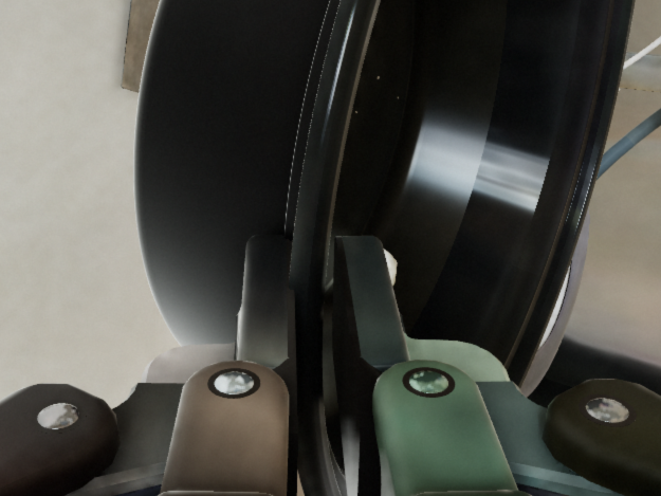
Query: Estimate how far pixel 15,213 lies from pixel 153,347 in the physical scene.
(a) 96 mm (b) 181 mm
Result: (a)
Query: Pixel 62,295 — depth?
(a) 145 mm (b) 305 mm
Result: (b)
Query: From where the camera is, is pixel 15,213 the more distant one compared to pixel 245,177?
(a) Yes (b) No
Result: (a)
